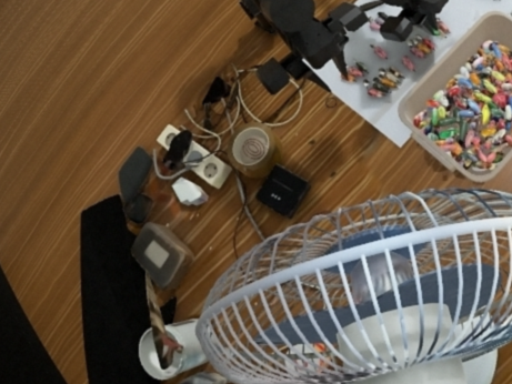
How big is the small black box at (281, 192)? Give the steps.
Real size: about 8.2 cm
Endpoints: (272, 209), (294, 173)
Apparent size = sqrt((294 - 272)^2 + (209 - 173)^2) = 42 px
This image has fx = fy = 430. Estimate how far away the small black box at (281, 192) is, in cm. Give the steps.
Depth = focal length * real size / apparent size = 430 * 8.2 / 42 = 84.0 cm
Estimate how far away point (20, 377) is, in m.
0.748
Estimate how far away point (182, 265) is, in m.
0.838
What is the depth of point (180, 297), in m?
0.859
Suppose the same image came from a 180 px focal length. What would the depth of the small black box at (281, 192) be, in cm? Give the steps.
Depth = focal length * real size / apparent size = 180 * 8.2 / 42 = 35.1 cm
